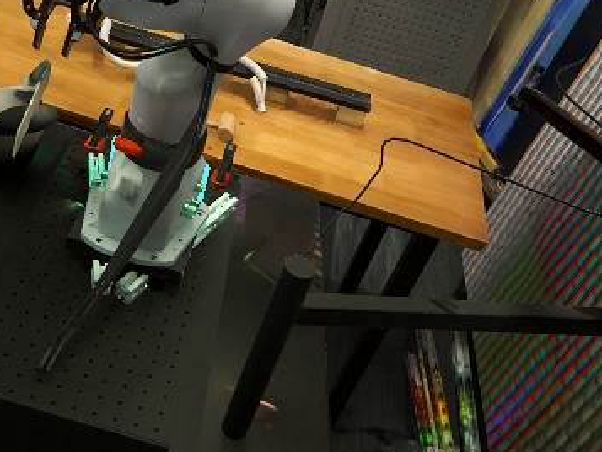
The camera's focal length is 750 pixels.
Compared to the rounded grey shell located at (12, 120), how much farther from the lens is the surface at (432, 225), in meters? around 0.44 meters
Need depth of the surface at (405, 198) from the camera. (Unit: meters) around 1.52 meters
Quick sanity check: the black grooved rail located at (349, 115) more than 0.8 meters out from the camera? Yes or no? yes
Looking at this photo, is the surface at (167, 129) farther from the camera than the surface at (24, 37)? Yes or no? no
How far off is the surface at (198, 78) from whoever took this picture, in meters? around 0.96 meters
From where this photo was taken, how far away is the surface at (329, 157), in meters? around 1.55 meters
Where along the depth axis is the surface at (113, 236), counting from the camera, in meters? around 1.01 meters
